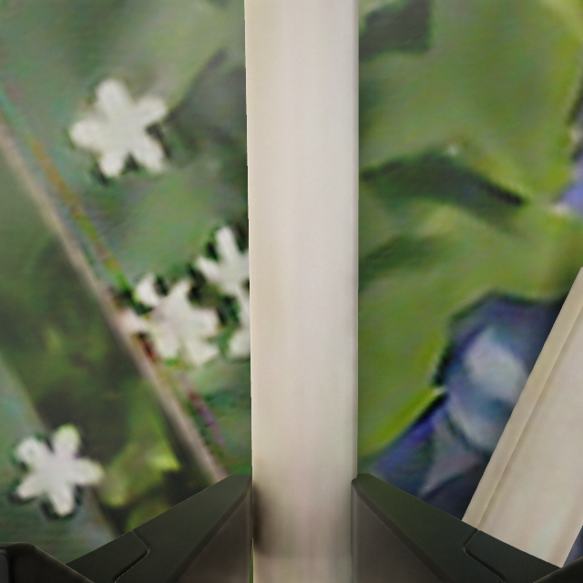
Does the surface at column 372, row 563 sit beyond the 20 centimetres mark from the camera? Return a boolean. False
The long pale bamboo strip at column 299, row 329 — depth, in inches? 3 inches, roughly.
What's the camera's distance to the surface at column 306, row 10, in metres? 0.08 metres from the camera.
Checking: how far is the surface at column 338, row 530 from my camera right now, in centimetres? The depth is 9 centimetres.
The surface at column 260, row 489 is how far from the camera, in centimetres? Close to 9 centimetres.
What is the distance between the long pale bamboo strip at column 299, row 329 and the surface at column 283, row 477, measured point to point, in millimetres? Straight line: 26 millimetres.
